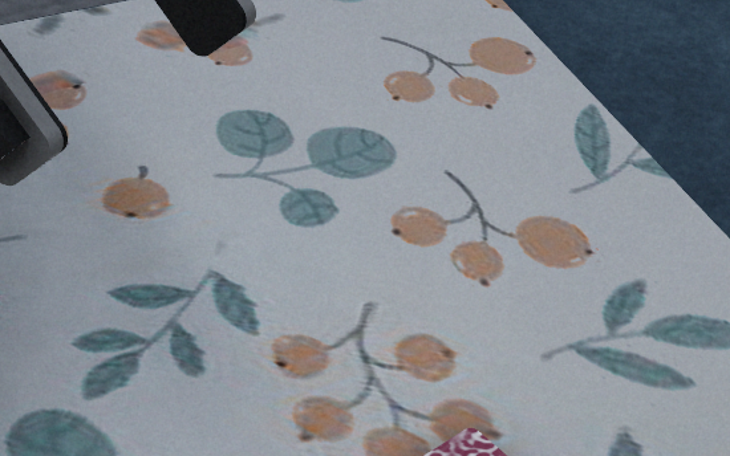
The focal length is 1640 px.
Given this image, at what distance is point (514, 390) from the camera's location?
1.801 ft

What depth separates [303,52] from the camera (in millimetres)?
688

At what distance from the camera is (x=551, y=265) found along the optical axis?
0.60 meters

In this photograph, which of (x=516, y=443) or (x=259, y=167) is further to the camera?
(x=259, y=167)

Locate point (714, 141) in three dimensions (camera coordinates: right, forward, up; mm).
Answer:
(143, 670, 36)

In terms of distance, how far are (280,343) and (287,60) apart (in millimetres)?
168

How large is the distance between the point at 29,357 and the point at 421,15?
263 millimetres

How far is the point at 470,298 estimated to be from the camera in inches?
22.89

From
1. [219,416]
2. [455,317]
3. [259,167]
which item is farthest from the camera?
[259,167]

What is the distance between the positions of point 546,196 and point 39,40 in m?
0.22

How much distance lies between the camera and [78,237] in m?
0.59

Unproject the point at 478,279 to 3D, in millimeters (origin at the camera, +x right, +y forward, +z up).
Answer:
(41, 590, -18)

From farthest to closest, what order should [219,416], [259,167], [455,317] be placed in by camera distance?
1. [259,167]
2. [455,317]
3. [219,416]

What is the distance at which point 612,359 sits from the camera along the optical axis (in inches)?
22.24

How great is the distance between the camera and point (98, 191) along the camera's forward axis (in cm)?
60.6

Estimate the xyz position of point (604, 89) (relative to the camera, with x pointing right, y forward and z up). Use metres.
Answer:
(0.101, 0.691, 0.058)

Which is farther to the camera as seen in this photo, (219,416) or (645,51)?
(645,51)

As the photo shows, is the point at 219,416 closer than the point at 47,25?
Yes

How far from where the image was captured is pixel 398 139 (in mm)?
649

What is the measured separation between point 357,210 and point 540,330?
3.43 inches

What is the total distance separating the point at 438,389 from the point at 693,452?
3.38 inches

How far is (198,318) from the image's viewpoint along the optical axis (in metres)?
0.56

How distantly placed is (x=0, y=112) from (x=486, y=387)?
234 mm
